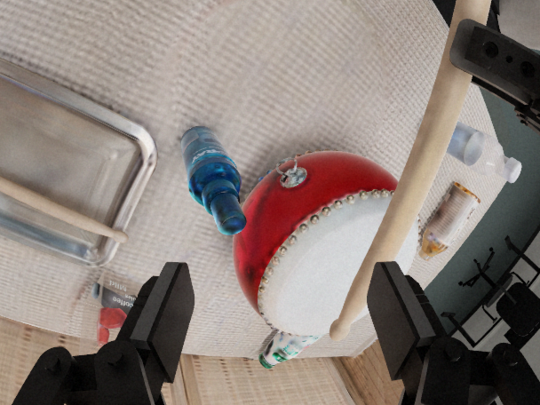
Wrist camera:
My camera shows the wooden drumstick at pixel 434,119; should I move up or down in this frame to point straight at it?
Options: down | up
up

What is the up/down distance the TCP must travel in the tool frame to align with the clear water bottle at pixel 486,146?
Up 0.017 m

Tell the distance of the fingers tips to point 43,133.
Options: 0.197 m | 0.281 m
0.281 m

